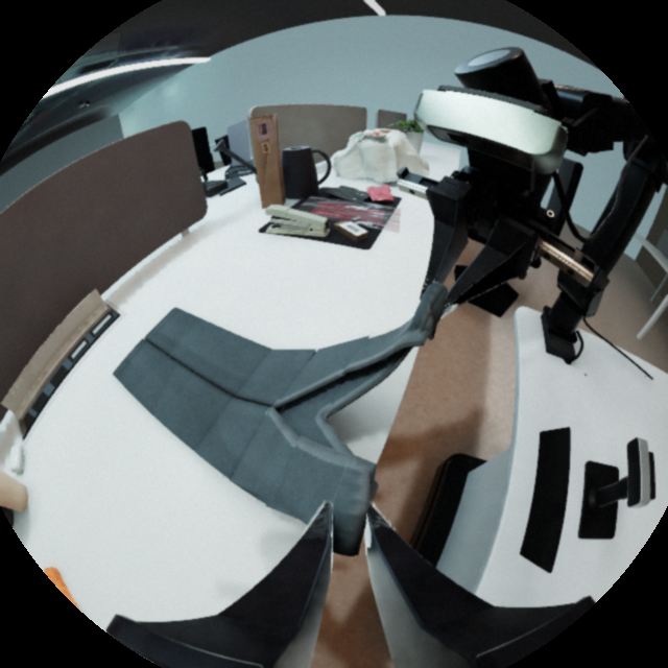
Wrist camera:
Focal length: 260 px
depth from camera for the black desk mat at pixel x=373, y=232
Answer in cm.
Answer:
57.6
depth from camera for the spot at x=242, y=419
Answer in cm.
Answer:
24.9
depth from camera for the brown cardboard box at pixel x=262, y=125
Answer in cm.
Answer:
51.3
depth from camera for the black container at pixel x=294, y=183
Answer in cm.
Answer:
70.3
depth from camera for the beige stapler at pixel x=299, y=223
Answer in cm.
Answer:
55.9
